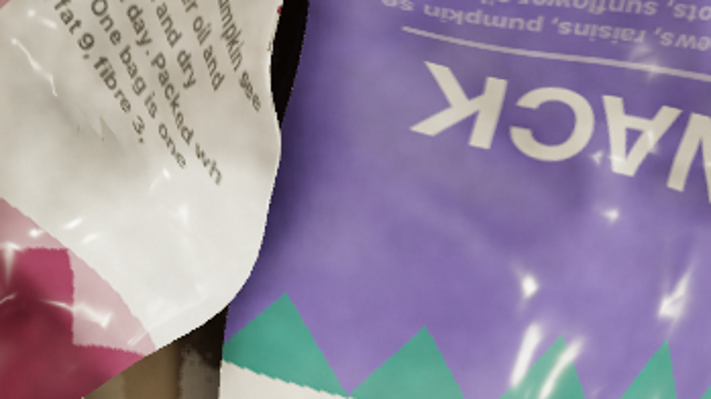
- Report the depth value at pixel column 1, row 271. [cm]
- about 14.6 cm
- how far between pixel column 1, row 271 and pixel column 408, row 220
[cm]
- about 4.1 cm
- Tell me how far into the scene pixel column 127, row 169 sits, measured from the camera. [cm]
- about 14.8 cm
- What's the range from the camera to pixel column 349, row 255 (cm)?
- about 15.7 cm
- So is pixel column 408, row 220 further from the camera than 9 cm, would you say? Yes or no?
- yes
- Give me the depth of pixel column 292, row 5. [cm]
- about 16.5 cm
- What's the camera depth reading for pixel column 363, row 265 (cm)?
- about 15.7 cm
